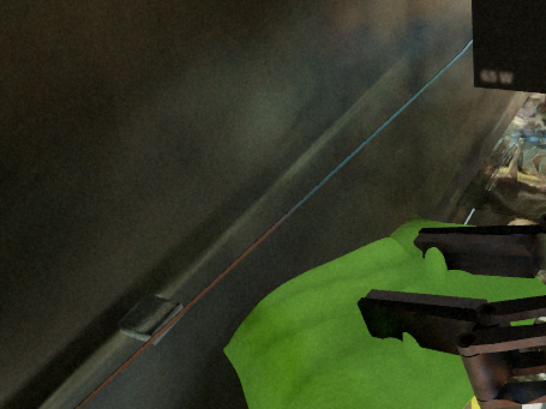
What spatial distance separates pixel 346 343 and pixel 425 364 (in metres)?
0.039

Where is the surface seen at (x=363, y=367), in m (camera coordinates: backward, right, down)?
(-0.316, 0.041, 0.073)

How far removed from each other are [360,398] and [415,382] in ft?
0.089

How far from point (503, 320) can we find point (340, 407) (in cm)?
8.2

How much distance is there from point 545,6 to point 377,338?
31.2 cm

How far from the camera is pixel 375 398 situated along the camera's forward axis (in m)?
0.308

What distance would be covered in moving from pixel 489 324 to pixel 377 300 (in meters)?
0.062

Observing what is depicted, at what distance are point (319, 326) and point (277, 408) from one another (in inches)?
1.69

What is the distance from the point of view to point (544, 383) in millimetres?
270

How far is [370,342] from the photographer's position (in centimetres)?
33.8

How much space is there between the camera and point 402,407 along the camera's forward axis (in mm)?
308

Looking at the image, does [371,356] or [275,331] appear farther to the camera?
[275,331]

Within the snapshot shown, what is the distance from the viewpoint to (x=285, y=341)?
34.2 centimetres

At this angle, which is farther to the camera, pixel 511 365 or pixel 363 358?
pixel 363 358

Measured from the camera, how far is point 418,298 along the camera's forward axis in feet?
1.038

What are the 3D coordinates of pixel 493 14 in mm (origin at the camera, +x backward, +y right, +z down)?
(-538, 171, -147)

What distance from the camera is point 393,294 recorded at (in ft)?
1.073

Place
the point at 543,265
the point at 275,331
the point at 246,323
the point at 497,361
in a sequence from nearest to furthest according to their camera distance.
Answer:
the point at 497,361
the point at 543,265
the point at 275,331
the point at 246,323

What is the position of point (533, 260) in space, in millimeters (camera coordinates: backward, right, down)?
(-327, 122, 26)

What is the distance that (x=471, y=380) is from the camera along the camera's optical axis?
273mm

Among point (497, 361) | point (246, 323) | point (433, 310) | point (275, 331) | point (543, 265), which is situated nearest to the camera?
point (497, 361)

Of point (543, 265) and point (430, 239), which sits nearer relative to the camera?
point (543, 265)

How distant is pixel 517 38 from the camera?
0.538m
